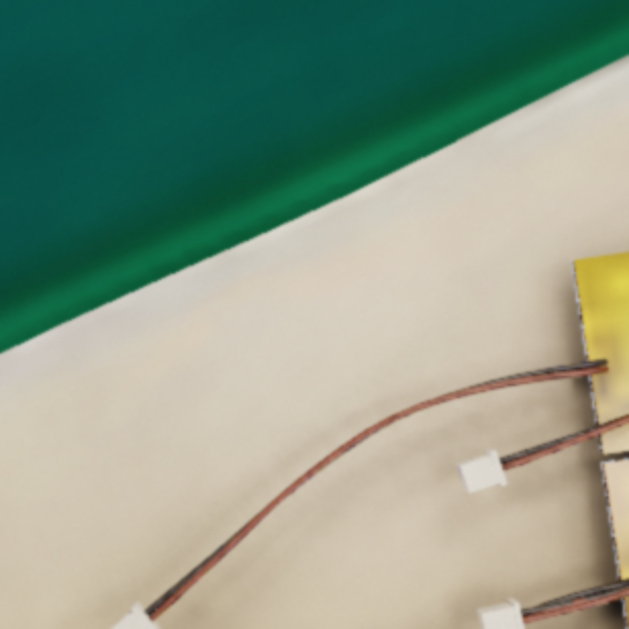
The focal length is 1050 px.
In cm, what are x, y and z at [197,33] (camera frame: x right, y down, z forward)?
(-1.5, -3.5, 13.2)

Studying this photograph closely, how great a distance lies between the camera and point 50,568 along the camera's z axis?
0.394ft

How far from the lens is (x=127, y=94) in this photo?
0.131 meters

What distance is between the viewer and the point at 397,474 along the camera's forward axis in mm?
124

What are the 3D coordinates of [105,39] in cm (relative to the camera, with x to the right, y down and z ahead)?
(-2.6, -3.4, 13.1)

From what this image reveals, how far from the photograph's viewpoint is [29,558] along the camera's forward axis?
120 millimetres

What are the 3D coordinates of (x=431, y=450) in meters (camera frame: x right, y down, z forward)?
(0.014, 0.016, 0.124)

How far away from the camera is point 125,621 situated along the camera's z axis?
0.113 m

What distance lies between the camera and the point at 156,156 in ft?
0.432

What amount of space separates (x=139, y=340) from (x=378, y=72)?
0.046m

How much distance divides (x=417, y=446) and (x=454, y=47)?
50 millimetres

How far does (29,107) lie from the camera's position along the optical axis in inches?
5.13

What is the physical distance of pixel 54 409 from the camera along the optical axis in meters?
0.120

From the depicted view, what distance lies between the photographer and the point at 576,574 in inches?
4.94

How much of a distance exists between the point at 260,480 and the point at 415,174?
1.58 inches
